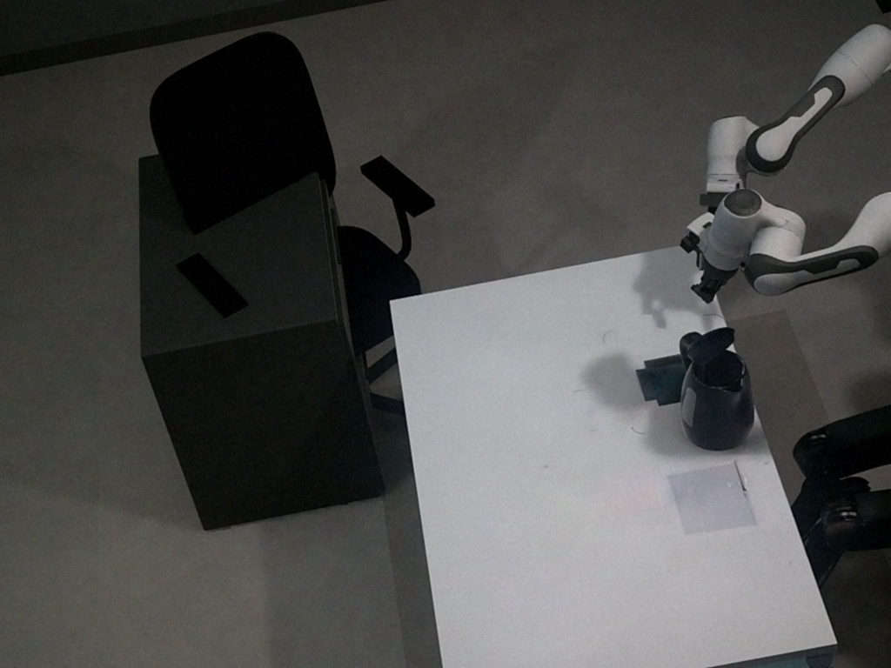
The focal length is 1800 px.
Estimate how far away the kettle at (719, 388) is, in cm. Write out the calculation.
Physical size: about 14.7 cm
Endpoints: (682, 389), (751, 388)
Size in pixels = sqrt((751 - 682)^2 + (389 - 388)^2) = 69 px
Depth = focal length * physical size / size in pixels = 1800 * 14.7 / 69 = 383.5 cm
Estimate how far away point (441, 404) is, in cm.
412.9
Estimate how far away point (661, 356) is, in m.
4.14
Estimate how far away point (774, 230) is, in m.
3.47
